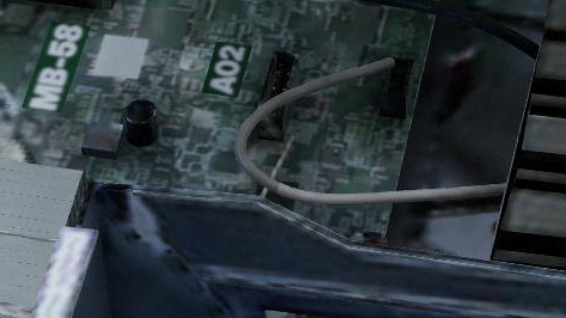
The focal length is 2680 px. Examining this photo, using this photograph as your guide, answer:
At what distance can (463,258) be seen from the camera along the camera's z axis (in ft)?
1.467

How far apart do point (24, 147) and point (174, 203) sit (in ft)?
0.641

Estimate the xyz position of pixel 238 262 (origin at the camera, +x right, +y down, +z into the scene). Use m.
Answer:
(-0.008, 0.018, 0.460)

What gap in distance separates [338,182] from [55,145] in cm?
6.9

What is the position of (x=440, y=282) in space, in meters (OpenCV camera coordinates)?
(0.027, 0.021, 0.453)

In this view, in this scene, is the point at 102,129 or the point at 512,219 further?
the point at 102,129

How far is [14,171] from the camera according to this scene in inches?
24.77

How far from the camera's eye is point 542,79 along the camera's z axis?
573 mm

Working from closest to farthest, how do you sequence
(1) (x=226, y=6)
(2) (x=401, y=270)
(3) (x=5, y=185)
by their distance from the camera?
(2) (x=401, y=270) < (3) (x=5, y=185) < (1) (x=226, y=6)

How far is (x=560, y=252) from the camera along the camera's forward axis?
548mm

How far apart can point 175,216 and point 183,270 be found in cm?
1.5

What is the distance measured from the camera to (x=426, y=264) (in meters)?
0.450

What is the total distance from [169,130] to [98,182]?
2.3cm

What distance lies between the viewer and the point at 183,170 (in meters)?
0.636

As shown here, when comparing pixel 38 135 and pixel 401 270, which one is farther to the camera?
pixel 38 135

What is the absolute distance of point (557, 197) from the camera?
0.552m

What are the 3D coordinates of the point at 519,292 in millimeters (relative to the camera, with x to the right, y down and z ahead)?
(40, 22, 450)

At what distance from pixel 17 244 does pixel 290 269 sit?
168mm

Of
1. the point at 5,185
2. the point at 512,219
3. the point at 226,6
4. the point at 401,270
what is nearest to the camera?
the point at 401,270

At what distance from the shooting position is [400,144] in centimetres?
63.9

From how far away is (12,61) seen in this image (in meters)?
0.659

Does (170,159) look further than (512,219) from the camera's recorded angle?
Yes

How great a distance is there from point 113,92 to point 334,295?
20.1cm
